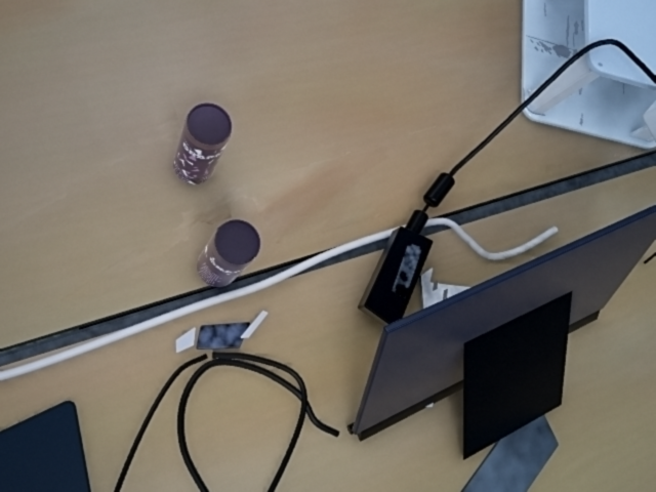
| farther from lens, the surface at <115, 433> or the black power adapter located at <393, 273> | the black power adapter located at <393, 273> |
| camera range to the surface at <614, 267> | 0.804m |
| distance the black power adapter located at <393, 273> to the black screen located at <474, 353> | 0.143m |
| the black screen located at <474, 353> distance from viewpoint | 0.744m |
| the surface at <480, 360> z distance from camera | 0.755m |
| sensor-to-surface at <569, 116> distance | 0.996m |
